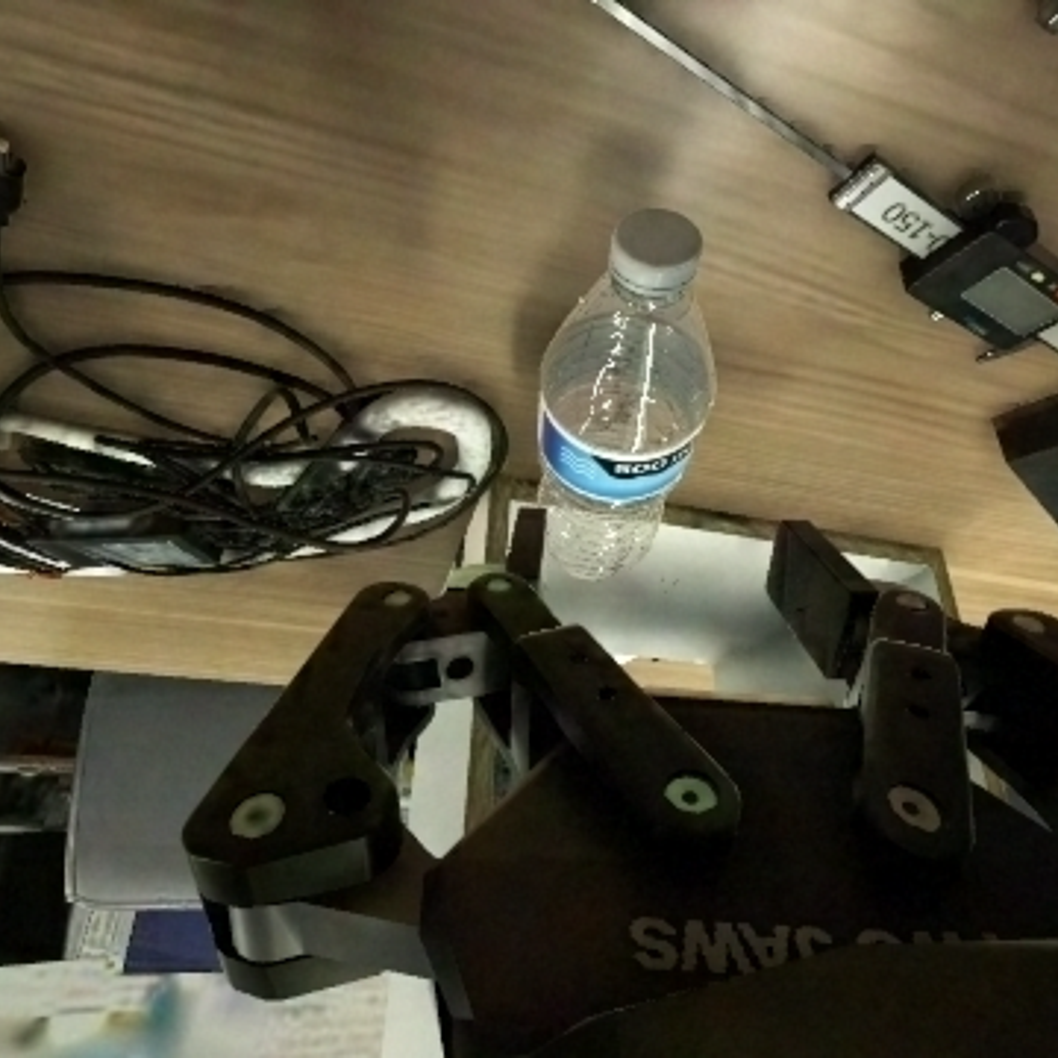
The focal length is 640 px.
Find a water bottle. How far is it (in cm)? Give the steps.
Location: (595, 439)
Edge pixels: (540, 411), (693, 444)
Span in the image = √((693 - 540)² + (444 - 411)²) = 157 px
Real span ≈ 5.7 cm
Depth = focal length · real span / span in the image = 640 · 5.7 / 157 = 23.2 cm
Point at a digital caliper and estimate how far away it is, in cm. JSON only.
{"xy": [1033, 298], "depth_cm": 22.0}
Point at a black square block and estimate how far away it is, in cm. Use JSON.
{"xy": [1044, 462], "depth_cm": 29.0}
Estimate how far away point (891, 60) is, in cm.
16.7
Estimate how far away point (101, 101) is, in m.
0.184
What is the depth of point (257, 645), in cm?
73.6
